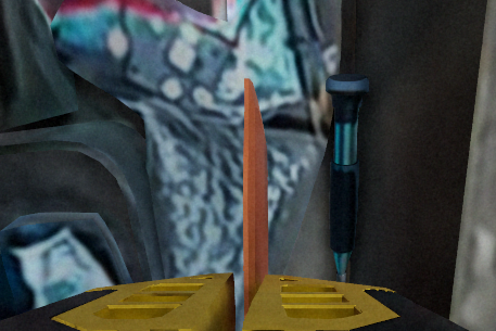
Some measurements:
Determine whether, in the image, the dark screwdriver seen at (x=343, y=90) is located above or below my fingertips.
above
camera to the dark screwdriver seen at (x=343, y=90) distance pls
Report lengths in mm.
around 184 millimetres
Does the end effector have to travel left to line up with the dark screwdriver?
no
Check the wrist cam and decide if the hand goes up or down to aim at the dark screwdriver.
up
